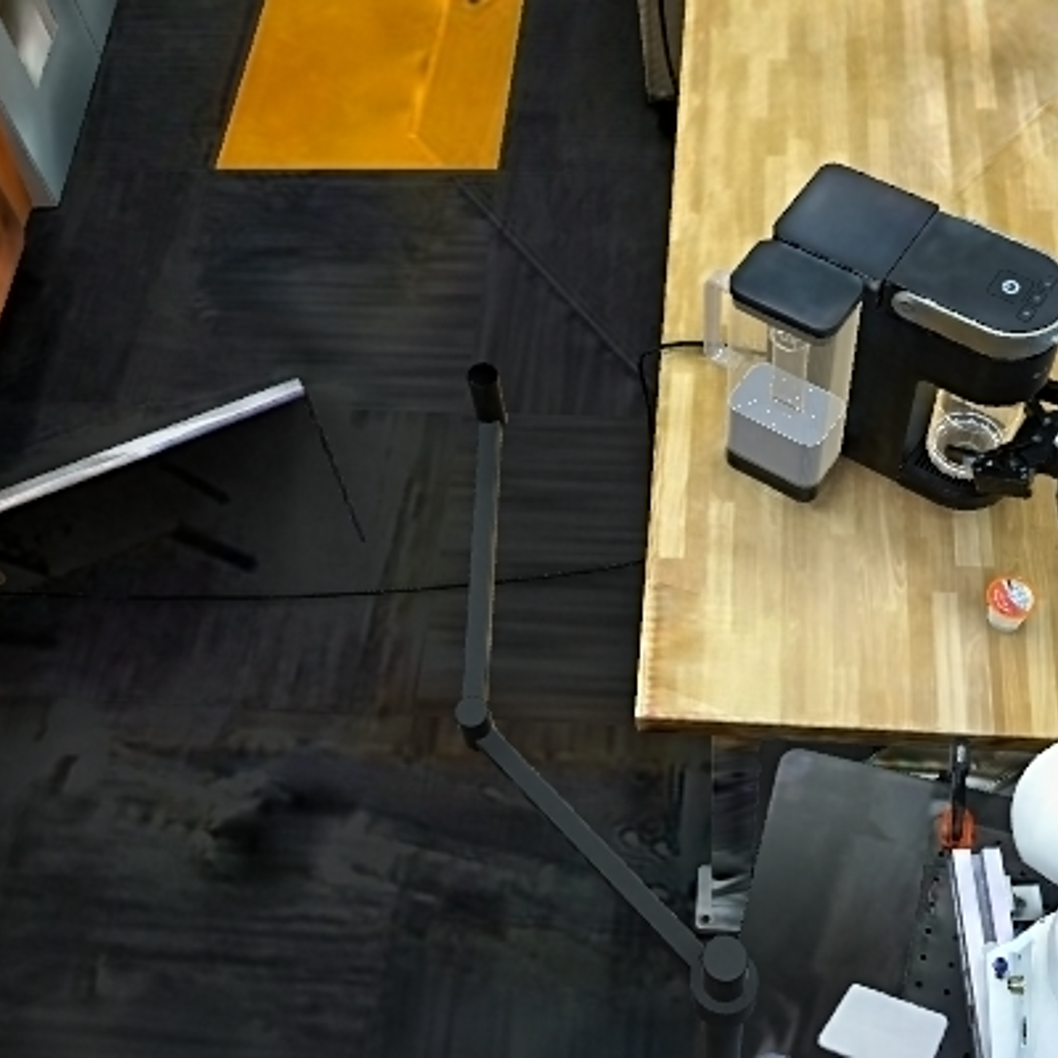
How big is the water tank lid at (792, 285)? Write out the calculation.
Actual size: about 12.2 cm
Opposite edges: (741, 262), (851, 313)
Size in the image = sqrt((851 - 741)^2 + (313 - 262)^2) = 121 px
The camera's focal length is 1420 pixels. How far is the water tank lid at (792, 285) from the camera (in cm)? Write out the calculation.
Depth = focal length * actual size / size in the image = 1420 * 12.2 / 121 = 143.2 cm
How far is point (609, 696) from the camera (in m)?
2.305
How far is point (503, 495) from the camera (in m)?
2.524
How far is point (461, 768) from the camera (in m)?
2.259
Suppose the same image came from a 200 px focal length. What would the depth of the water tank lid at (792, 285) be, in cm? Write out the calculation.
Depth = focal length * actual size / size in the image = 200 * 12.2 / 121 = 20.2 cm
